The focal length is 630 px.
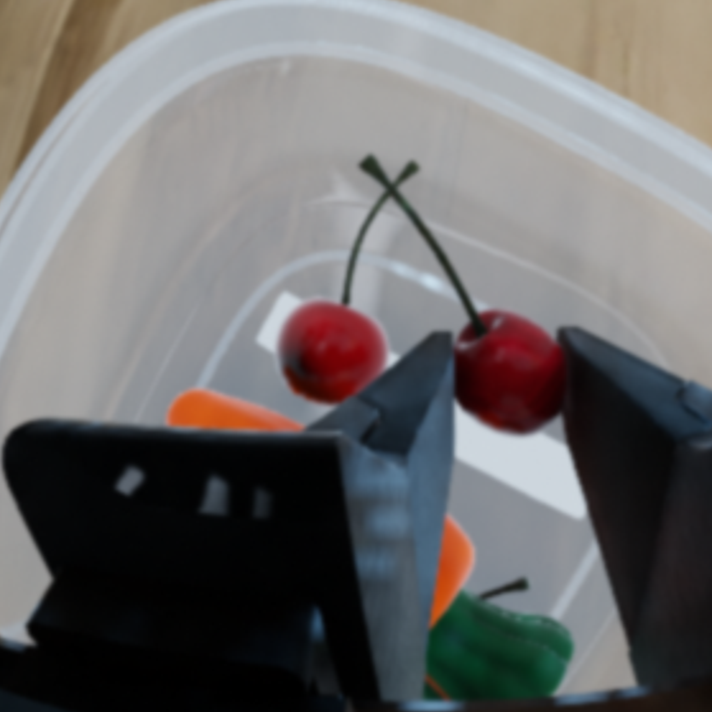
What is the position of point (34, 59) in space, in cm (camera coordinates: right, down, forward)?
(-10.3, -8.6, 16.4)

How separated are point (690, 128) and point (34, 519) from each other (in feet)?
0.511

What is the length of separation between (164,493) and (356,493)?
0.54 inches

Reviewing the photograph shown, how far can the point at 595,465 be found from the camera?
8.7 cm

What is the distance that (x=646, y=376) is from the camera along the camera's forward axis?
3.08 inches

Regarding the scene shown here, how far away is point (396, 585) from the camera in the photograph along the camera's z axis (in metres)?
0.060

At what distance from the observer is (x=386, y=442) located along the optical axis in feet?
0.220

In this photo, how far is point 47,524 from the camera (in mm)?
48

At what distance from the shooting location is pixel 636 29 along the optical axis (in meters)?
0.136

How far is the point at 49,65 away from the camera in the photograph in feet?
0.534

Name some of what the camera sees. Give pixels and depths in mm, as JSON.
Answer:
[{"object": "dark red cherry", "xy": [496, 350], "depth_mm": 94}]

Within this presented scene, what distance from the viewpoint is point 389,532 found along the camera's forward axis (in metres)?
0.056

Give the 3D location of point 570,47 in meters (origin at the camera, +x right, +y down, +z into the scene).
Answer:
(0.053, -0.077, 0.139)
